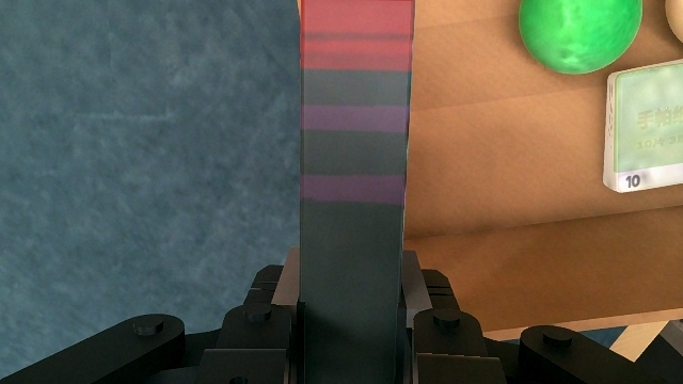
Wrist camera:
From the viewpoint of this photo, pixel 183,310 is 429 mm away.
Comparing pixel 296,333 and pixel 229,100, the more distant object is pixel 229,100.
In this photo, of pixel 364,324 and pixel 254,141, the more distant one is pixel 254,141.
